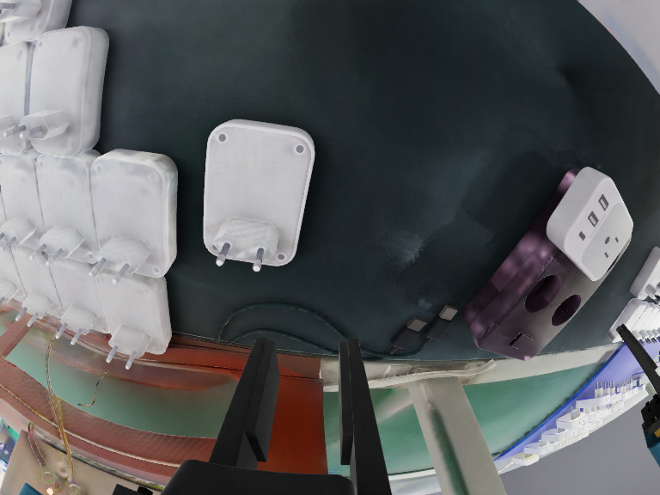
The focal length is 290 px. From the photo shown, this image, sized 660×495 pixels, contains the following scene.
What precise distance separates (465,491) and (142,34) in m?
0.40

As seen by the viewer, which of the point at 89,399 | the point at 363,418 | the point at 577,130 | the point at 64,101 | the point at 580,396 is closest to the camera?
the point at 363,418

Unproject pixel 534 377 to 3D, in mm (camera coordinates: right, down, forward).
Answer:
(335, 214, 366)

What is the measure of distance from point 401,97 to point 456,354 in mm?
263

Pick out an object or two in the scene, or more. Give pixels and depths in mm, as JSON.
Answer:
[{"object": "white adapter", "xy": [596, 213], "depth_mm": 130}]

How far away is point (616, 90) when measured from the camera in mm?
141

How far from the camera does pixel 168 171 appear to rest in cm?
15.3

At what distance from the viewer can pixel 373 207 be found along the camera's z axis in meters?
0.19

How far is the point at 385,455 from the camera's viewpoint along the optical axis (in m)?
0.46

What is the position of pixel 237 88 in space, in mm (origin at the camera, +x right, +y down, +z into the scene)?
(-53, -91, 145)

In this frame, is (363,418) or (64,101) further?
(64,101)

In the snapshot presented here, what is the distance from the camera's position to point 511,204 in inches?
7.67

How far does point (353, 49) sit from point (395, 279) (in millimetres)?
165

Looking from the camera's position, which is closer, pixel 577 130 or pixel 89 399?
pixel 577 130

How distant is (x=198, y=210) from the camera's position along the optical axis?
0.596 ft

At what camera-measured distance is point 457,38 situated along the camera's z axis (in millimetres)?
134

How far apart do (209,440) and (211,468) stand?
226mm

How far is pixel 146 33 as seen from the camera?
0.12 m
